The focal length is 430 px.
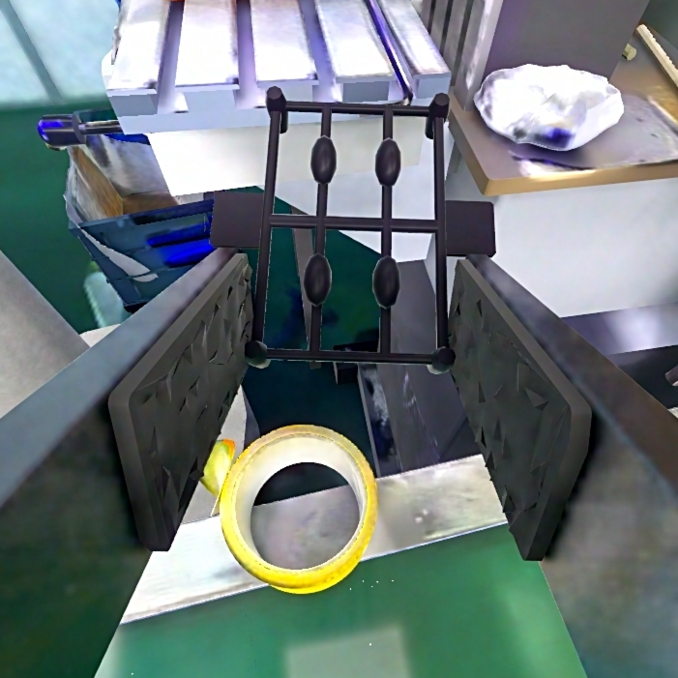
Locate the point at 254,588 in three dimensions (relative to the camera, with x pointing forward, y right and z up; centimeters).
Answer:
(27.4, -5.3, -15.9)

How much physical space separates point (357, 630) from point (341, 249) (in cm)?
127.6

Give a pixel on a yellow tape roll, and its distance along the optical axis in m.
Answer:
(338, 453), 0.278 m

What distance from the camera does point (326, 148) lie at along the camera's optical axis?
93 millimetres

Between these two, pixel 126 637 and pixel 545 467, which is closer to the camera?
pixel 545 467

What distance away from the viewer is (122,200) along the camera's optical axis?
119.9 cm

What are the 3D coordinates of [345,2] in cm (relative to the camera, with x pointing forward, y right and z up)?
(23.0, 0.4, 17.9)

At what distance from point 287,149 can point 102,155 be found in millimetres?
1049

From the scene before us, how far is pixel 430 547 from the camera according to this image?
289 millimetres

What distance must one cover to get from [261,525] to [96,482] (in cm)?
28.0

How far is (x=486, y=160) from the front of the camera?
0.269 metres

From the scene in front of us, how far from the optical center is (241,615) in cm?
26.9

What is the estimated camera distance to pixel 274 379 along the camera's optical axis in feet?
3.881

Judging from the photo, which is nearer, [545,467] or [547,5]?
[545,467]

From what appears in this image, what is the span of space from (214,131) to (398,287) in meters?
0.161

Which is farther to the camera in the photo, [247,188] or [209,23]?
[247,188]

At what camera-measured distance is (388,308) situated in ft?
0.293

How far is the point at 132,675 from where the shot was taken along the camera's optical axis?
0.830 feet

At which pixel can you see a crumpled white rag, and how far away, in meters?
(581, 113), 0.250 meters
